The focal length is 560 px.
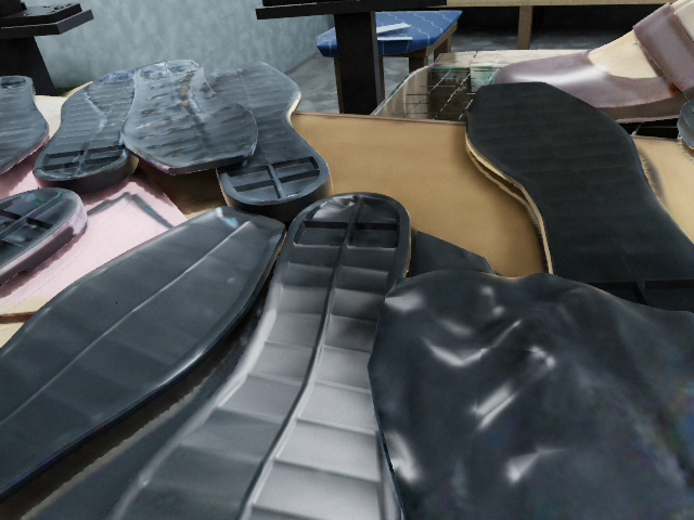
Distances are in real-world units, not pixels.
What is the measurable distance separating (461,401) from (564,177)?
152 mm

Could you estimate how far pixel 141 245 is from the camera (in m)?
0.241

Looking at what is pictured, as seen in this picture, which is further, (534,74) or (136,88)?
(534,74)

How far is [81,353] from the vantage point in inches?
7.50

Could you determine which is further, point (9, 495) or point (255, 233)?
point (255, 233)

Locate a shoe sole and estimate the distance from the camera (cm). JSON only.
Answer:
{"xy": [162, 125], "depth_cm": 33.5}

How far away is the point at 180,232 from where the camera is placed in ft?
0.815

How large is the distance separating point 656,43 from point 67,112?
1.368 ft

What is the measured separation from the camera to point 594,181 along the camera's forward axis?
248 mm

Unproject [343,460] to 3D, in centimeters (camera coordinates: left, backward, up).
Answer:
(0.1, -14.7, -5.3)

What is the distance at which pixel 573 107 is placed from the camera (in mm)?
321

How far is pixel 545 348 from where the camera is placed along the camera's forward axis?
5.65 inches

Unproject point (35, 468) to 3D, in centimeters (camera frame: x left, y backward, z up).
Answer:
(8.5, -15.3, -5.7)

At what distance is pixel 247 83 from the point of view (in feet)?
1.359

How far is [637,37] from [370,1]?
294mm

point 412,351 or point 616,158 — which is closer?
point 412,351

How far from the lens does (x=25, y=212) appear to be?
26.7cm

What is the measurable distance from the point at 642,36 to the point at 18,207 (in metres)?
0.414
